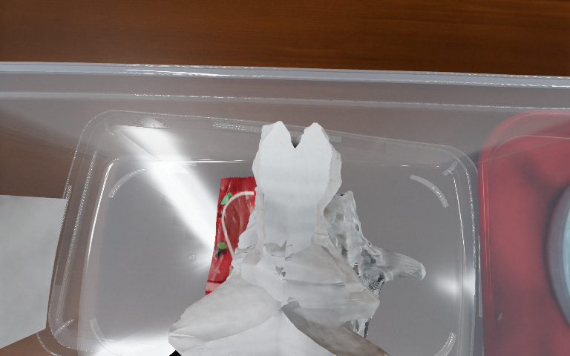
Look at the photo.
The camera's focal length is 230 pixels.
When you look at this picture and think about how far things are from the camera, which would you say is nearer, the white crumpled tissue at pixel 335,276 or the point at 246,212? white crumpled tissue at pixel 335,276
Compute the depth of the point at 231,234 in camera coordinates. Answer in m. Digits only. 0.170
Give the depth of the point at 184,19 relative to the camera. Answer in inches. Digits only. 8.3
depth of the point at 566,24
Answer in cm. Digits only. 20.2
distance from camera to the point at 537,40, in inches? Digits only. 7.9
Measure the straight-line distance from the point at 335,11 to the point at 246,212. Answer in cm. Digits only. 19.7
